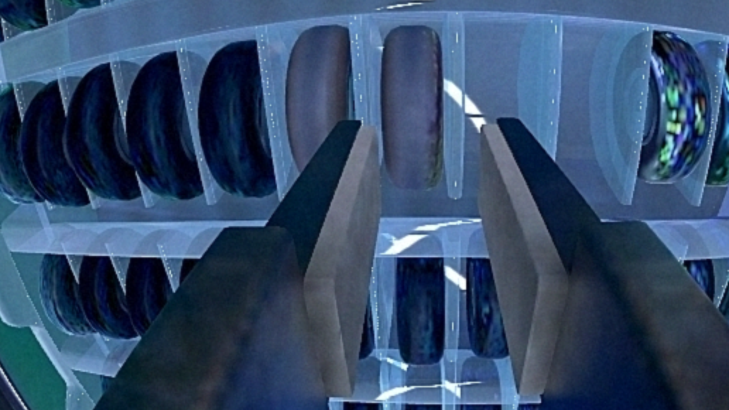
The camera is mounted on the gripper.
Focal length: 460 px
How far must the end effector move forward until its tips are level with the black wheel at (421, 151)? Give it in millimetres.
15

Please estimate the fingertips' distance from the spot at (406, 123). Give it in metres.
0.016

